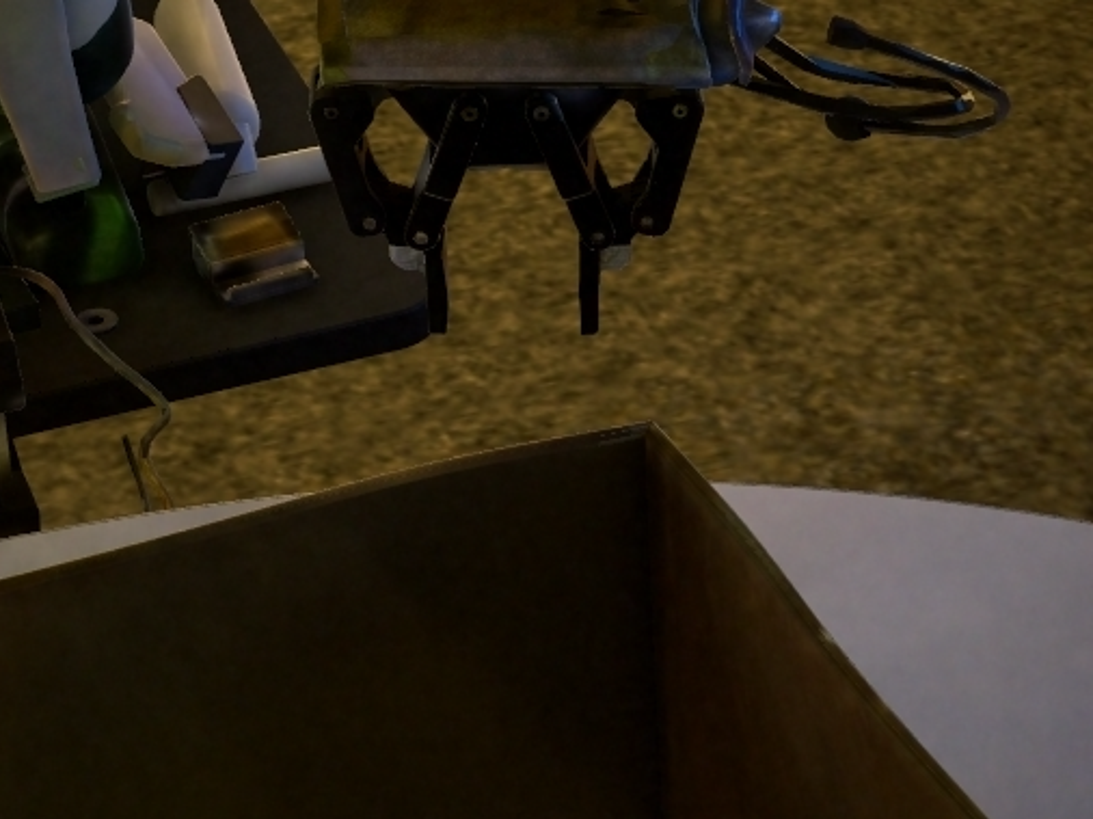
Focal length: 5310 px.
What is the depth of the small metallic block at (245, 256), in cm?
226.2
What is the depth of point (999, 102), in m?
1.79
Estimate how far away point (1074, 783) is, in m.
1.98
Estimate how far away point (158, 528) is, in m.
2.15
